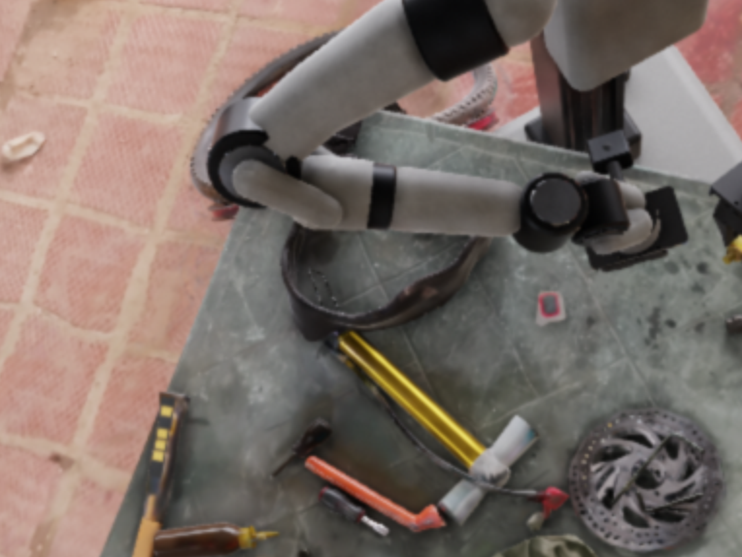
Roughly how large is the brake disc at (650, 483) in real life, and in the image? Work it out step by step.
True span ≈ 15.2 cm
Endpoints: (650, 407), (650, 541)
Span in the image = 541 - 407 = 134 px
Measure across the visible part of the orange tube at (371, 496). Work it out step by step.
True span ≈ 16.5 cm
Endpoints: (320, 476), (443, 525)
Span in the image = √((443 - 320)² + (525 - 476)²) = 132 px
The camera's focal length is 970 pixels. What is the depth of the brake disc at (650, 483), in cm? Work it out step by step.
Distance = focal length × true span / span in the image = 970 × 15.2 / 134 = 110.0 cm
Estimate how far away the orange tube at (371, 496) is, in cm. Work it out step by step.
Distance = focal length × true span / span in the image = 970 × 16.5 / 132 = 121.2 cm
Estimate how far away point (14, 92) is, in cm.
244.3
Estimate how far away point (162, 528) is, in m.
1.272
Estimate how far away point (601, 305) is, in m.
1.169
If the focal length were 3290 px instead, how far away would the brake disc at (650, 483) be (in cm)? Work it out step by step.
Distance = focal length × true span / span in the image = 3290 × 15.2 / 134 = 373.2 cm
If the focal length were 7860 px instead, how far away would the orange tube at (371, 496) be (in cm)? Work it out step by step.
Distance = focal length × true span / span in the image = 7860 × 16.5 / 132 = 982.5 cm
